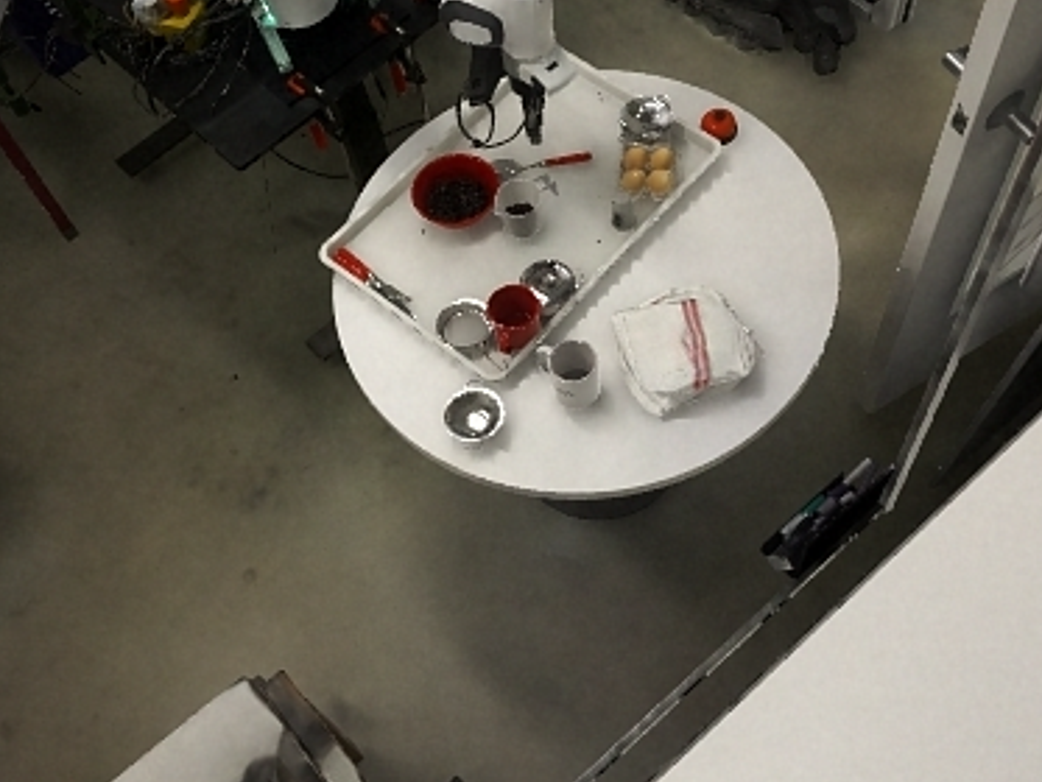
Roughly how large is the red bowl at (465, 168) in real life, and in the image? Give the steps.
Physical span ≈ 15.9 cm
Edges: (410, 191), (497, 191)
Span in pixels = 497 - 410 = 87 px
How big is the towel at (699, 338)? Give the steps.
Physical span ≈ 18.5 cm
Edges: (634, 360), (739, 326)
Span in pixels = sqrt((739 - 634)^2 + (360 - 326)^2) = 110 px
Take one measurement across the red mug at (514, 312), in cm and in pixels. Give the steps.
Physical span ≈ 11.1 cm
Edges: (504, 285), (527, 346)
Span in pixels = sqrt((527 - 504)^2 + (346 - 285)^2) = 65 px
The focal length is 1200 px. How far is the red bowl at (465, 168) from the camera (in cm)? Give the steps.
Distance from the camera = focal length * physical span / span in pixels = 1200 * 15.9 / 87 = 219.3 cm
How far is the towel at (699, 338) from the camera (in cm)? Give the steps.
Distance from the camera = focal length * physical span / span in pixels = 1200 * 18.5 / 110 = 201.8 cm
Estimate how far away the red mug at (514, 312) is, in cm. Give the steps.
Distance from the camera = focal length * physical span / span in pixels = 1200 * 11.1 / 65 = 204.9 cm
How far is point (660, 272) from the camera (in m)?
2.143
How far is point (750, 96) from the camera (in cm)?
321.5
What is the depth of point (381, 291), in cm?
216.6
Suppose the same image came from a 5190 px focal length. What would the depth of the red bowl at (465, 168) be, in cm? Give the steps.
Distance from the camera = focal length * physical span / span in pixels = 5190 * 15.9 / 87 = 948.5 cm
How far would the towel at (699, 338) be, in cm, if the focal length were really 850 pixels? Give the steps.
Distance from the camera = focal length * physical span / span in pixels = 850 * 18.5 / 110 = 143.0 cm
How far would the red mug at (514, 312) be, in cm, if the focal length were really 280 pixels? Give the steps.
Distance from the camera = focal length * physical span / span in pixels = 280 * 11.1 / 65 = 47.8 cm
